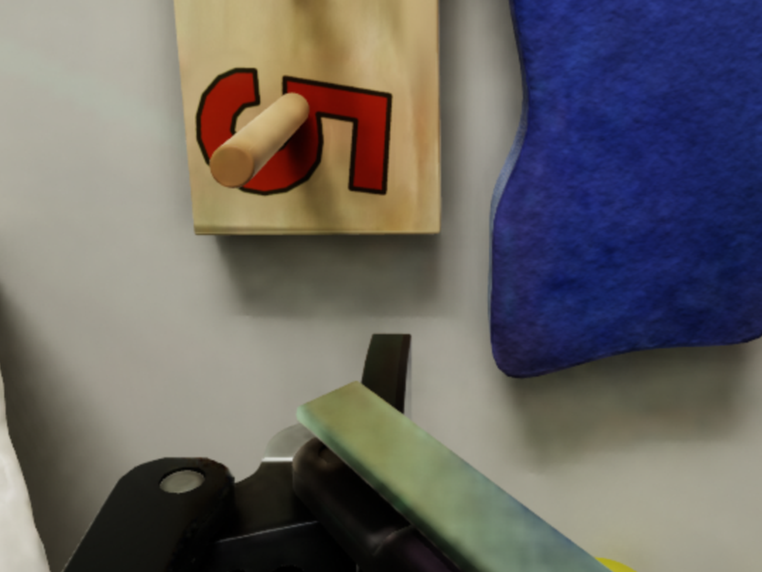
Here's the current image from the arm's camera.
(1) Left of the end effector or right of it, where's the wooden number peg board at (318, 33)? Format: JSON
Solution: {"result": "left"}
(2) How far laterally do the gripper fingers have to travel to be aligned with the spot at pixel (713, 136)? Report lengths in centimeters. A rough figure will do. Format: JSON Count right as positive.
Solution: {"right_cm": 2}
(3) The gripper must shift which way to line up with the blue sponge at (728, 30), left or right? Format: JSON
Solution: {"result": "right"}
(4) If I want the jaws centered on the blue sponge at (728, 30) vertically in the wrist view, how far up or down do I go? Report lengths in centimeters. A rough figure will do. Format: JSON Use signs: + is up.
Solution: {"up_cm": 6}
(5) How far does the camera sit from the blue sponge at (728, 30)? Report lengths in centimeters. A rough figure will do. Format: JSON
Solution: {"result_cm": 17}
